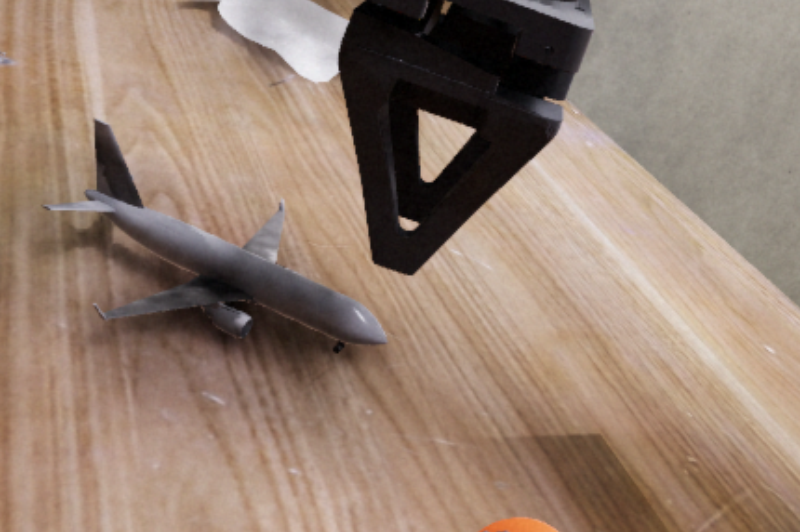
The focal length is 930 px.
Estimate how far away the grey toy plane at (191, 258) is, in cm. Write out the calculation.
Physical size ≈ 13.9 cm
Edges: (63, 202), (385, 344)
Size in the image = √((385 - 63)² + (344 - 202)²) = 352 px
Distance from the camera = focal length · physical size / size in the image = 930 · 13.9 / 352 = 36.7 cm
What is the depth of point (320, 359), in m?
0.363
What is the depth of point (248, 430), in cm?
31.4
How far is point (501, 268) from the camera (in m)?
0.486
